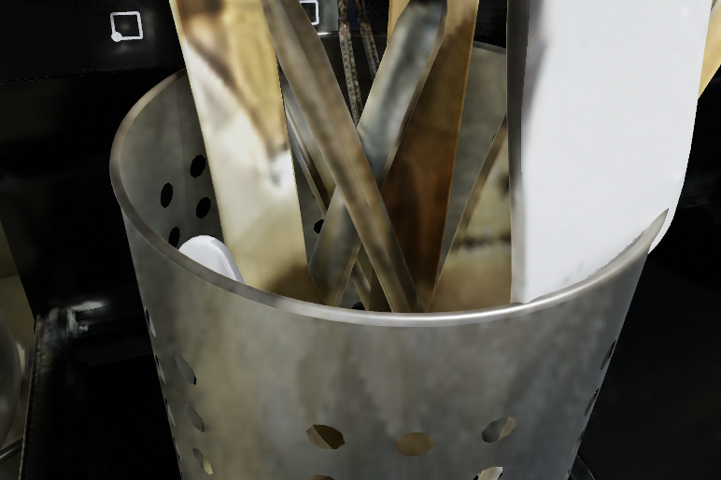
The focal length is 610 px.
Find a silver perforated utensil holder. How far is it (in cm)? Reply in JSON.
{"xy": [417, 362], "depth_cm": 9.4}
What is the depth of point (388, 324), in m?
0.09
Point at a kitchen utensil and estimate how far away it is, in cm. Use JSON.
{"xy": [289, 14], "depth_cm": 8.2}
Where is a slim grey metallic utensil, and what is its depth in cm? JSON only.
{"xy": [416, 49], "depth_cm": 14.0}
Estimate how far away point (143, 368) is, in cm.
31.5
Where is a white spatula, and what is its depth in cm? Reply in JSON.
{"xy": [601, 127], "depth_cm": 8.2}
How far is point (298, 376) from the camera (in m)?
0.10
